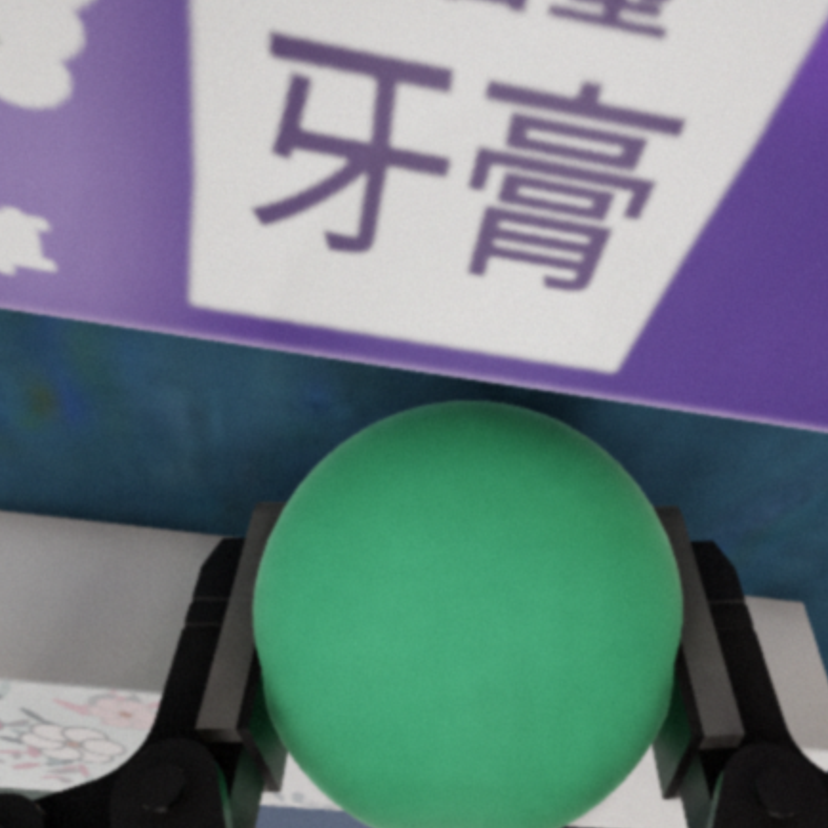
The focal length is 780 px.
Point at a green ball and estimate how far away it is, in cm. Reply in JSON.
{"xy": [506, 611], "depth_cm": 8.9}
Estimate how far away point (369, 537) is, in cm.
9.4
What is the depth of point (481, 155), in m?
0.07
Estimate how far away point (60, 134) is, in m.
0.07
